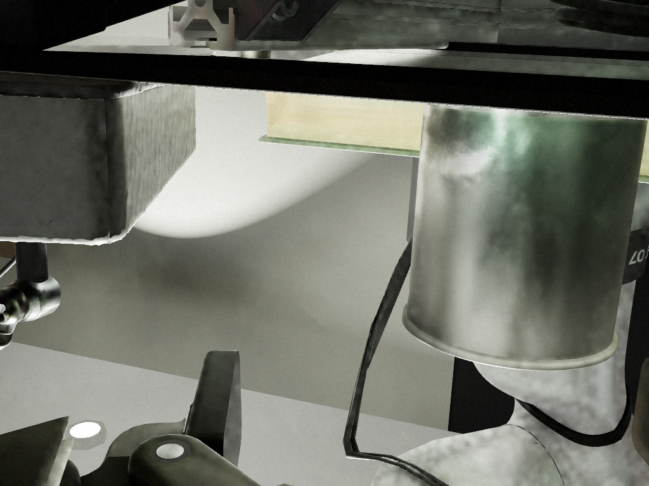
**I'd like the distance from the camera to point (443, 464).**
Its depth is about 52.1 cm.

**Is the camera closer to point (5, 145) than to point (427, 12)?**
Yes.

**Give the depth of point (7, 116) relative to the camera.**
Point (7, 116) sits about 12.4 cm away.

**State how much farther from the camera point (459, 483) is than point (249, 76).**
Point (459, 483) is farther by 37.8 cm.

